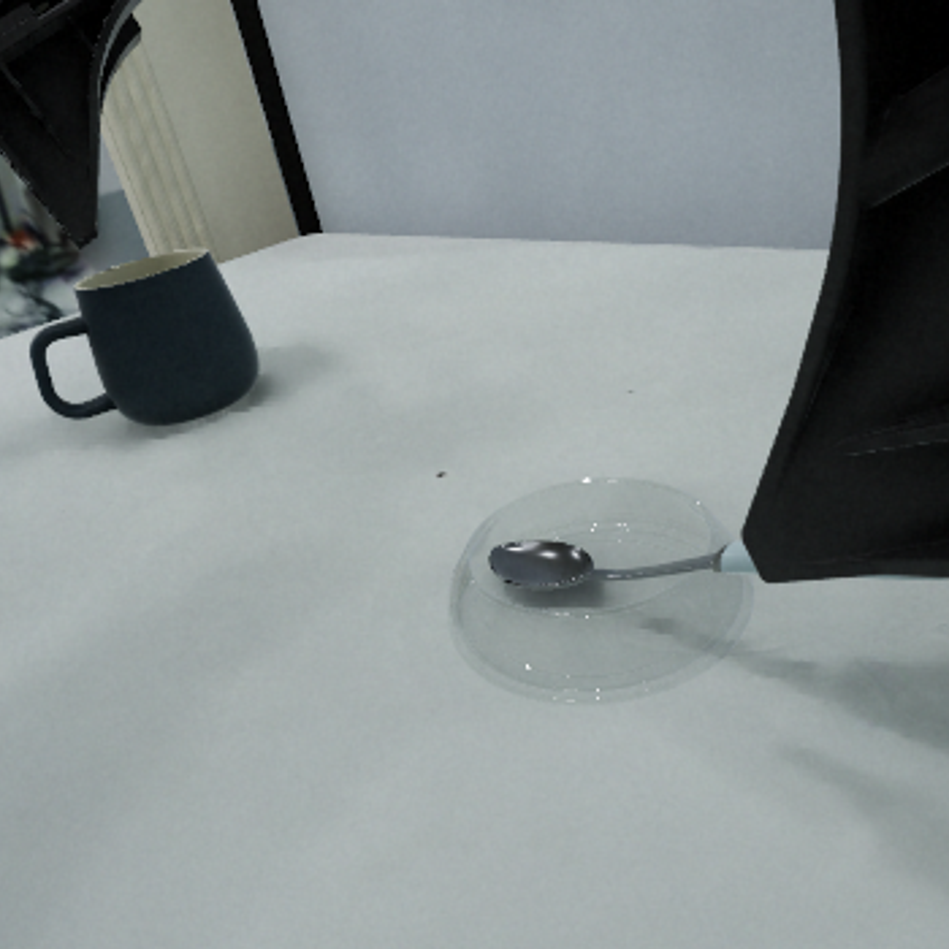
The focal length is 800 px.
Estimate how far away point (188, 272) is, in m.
0.46
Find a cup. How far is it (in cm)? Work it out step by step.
Position in the image: (145, 321)
Edges: (38, 382), (241, 314)
Apparent size = sqrt((241 - 38)**2 + (382 - 314)**2) = 214 px
Real size ~ 12.2 cm
Depth = focal length * real size / apparent size = 800 * 12.2 / 214 = 45.6 cm
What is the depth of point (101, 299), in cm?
44.6
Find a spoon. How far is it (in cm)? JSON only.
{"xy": [540, 570], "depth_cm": 26.9}
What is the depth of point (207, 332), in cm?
46.6
